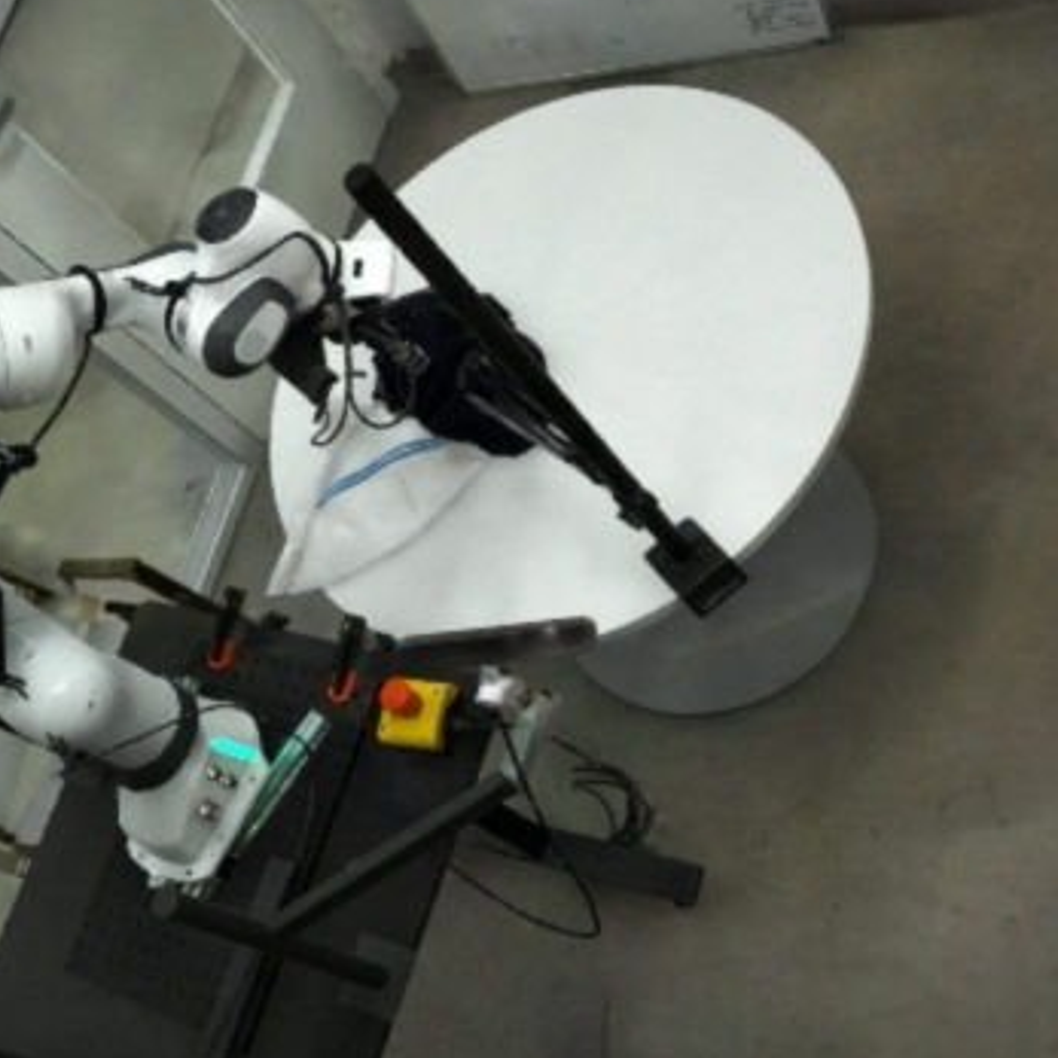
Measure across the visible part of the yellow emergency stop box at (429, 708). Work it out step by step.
Physical size: about 7.9 cm
Edge pixels: (425, 752), (432, 683)
Size in the image = sqrt((432 - 425)^2 + (752 - 683)^2) = 69 px
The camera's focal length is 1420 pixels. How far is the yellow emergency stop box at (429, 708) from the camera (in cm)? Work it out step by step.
Distance from the camera = focal length * physical size / size in the image = 1420 * 7.9 / 69 = 162.6 cm
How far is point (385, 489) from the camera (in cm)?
199.5
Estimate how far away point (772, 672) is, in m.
2.372
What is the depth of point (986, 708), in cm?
218.1
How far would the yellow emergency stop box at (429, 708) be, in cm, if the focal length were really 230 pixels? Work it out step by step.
Distance from the camera = focal length * physical size / size in the image = 230 * 7.9 / 69 = 26.3 cm
